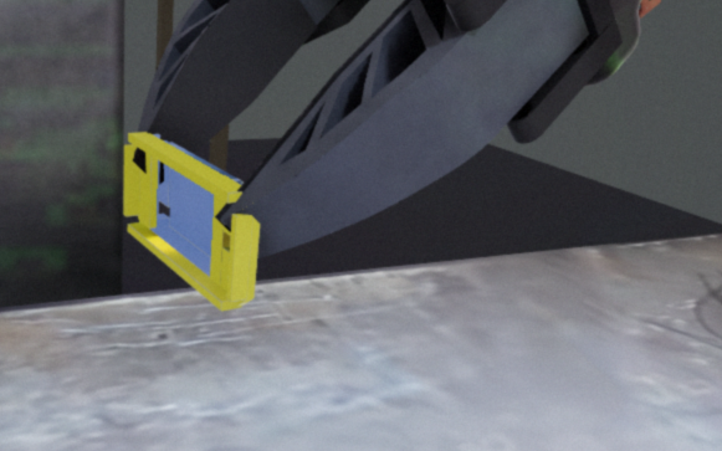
how far away is pixel (81, 167) from the camera in this shot

440 mm

pixel (108, 40) further from lens than pixel (333, 124)
Yes or no?

yes

distance from camera to pixel (370, 82)?

156 mm

What's the depth to pixel (434, 113)?

155 mm

